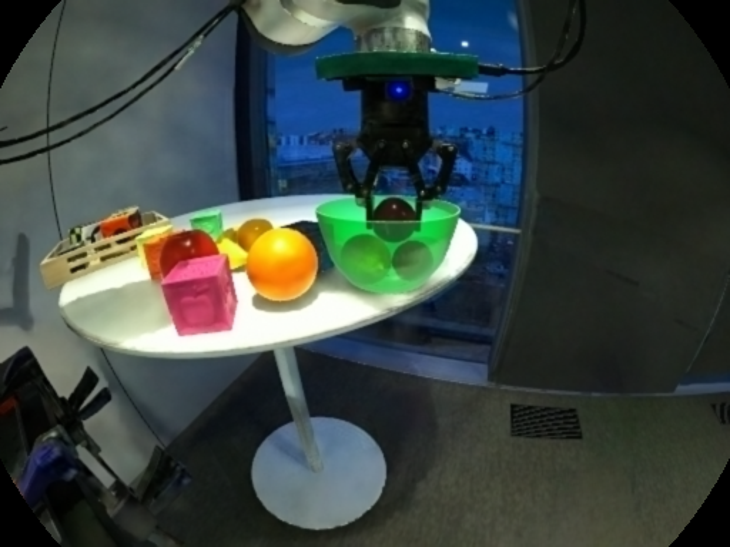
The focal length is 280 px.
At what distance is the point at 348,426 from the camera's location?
1.245 m

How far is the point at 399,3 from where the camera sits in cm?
18.5

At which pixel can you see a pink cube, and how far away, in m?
(204,304), 0.207 m

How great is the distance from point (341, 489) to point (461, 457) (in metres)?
0.552

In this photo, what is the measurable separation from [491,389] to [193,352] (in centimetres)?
162.6

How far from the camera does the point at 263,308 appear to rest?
0.850ft

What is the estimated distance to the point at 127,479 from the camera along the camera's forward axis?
72.9 cm

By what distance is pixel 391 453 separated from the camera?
110.3cm

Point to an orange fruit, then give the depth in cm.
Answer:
(273, 265), 23.1 cm

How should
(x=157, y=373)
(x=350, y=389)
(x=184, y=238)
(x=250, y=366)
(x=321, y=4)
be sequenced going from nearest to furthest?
(x=321, y=4) < (x=184, y=238) < (x=157, y=373) < (x=350, y=389) < (x=250, y=366)

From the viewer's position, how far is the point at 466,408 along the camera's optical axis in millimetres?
1323

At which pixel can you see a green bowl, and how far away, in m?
(404, 247), 0.230 m

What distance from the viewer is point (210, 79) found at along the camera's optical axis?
3.308 ft

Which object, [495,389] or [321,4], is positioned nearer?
[321,4]

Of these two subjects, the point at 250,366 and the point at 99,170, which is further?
the point at 250,366

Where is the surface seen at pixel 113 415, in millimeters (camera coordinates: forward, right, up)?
(744, -1066, -601)

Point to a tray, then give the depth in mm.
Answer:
[60,274], 297 mm

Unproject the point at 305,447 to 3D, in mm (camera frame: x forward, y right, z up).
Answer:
(908, -223, -659)

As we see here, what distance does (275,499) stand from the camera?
855 millimetres

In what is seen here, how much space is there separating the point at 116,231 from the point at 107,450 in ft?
3.553

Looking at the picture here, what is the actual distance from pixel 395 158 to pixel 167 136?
3.843 feet
